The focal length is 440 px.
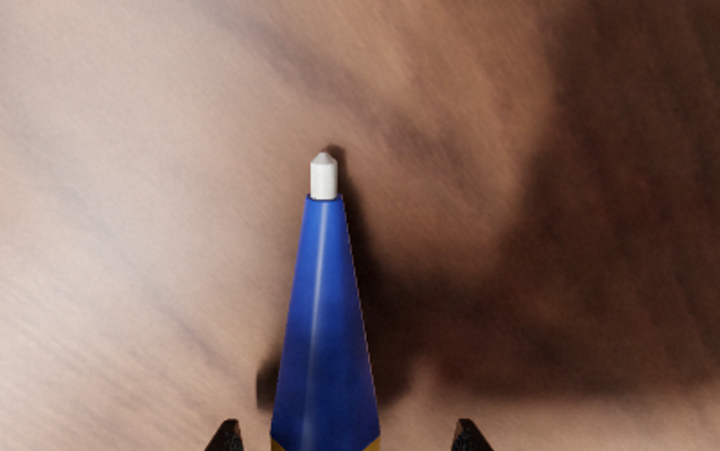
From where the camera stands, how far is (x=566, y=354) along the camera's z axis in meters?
0.115

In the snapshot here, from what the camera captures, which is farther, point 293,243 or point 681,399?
point 681,399

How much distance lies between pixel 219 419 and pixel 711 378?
0.130 metres

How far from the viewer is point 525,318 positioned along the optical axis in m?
0.109

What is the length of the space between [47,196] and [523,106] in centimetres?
9.5

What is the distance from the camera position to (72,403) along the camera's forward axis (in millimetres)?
115

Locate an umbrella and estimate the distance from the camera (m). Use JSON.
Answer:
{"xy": [318, 376], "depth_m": 0.089}

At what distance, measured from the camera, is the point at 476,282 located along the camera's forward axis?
103 mm

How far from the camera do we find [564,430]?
0.130m

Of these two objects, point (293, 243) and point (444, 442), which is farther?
point (444, 442)

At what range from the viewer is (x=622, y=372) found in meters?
0.119

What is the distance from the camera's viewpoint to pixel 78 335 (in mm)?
104

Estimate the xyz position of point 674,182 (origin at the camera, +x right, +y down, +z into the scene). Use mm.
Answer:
(64, -9, 93)

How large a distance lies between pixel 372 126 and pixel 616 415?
107 mm

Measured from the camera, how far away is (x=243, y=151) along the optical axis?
0.085 meters

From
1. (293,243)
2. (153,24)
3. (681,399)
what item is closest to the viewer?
(153,24)

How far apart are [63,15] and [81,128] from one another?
0.020m

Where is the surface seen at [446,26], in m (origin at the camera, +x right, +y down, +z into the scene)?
(0.015, -0.034, 0.076)
